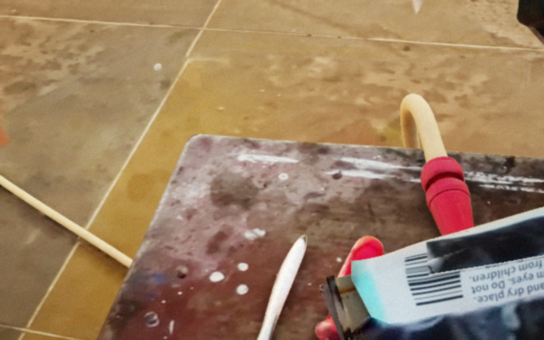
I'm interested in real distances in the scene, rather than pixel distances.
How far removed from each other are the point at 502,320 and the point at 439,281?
0.022 meters

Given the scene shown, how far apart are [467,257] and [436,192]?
42.2 centimetres

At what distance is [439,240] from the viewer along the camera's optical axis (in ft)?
0.857

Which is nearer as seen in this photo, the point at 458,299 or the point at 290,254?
the point at 458,299

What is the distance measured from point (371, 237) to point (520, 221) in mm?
397

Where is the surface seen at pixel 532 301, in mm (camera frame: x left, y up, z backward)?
(-71, -36, -238)

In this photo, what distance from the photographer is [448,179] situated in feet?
2.202

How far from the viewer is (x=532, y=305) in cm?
23.7

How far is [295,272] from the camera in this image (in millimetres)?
655

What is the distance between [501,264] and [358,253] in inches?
15.56

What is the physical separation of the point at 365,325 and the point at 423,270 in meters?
0.025

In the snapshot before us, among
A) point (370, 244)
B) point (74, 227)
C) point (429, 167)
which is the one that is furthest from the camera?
point (74, 227)

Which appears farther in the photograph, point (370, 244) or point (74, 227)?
point (74, 227)

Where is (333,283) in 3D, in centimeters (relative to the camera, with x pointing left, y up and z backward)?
(-1.8, -3.4, -26.3)

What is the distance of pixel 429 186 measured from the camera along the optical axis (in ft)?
2.260

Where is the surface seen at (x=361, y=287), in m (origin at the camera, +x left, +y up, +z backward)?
(-0.026, -0.034, -0.256)

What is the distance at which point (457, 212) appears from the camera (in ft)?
2.138

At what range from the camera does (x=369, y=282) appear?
0.256 metres

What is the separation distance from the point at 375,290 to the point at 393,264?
1.1 centimetres

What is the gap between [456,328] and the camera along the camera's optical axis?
0.781ft

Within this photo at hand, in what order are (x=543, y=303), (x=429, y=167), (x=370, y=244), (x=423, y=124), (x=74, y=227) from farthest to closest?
(x=74, y=227) > (x=423, y=124) > (x=429, y=167) > (x=370, y=244) > (x=543, y=303)

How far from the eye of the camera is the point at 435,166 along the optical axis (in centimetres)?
68.4
